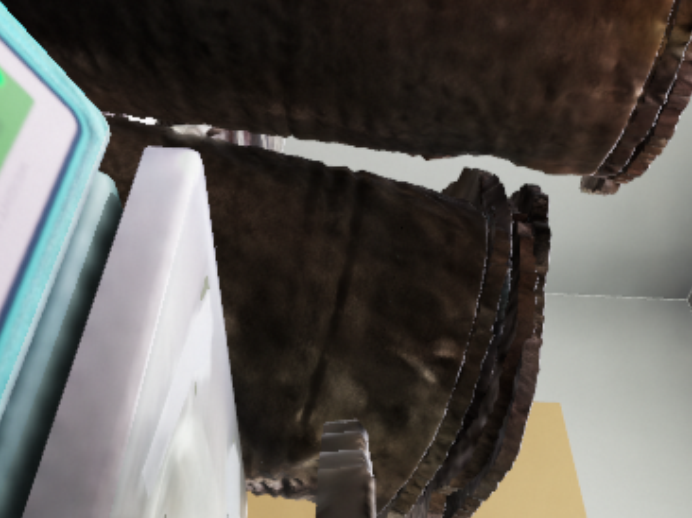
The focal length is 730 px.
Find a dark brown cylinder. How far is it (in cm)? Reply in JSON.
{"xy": [320, 339], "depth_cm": 34.2}
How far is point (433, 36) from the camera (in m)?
0.320
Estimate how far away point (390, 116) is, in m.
0.360
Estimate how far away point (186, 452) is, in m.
0.232
